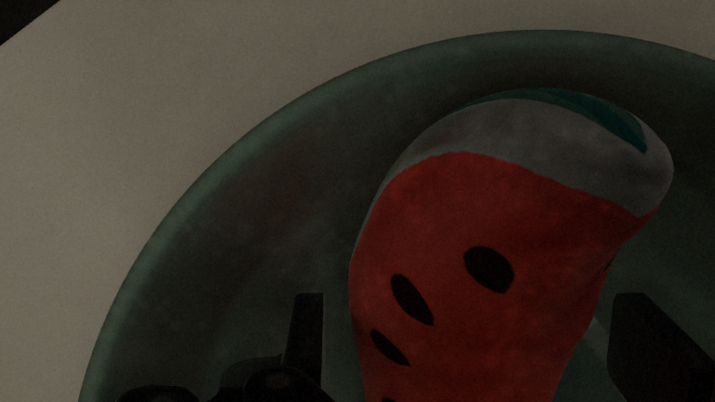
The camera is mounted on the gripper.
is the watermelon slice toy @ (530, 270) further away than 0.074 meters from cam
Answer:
Yes.
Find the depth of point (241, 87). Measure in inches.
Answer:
8.4 inches.
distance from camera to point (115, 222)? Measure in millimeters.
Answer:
213 millimeters.
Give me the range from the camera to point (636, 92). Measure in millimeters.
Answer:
132 millimeters.
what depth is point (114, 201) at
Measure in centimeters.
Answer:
21.3 centimeters.
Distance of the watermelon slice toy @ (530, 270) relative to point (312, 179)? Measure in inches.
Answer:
2.0 inches.
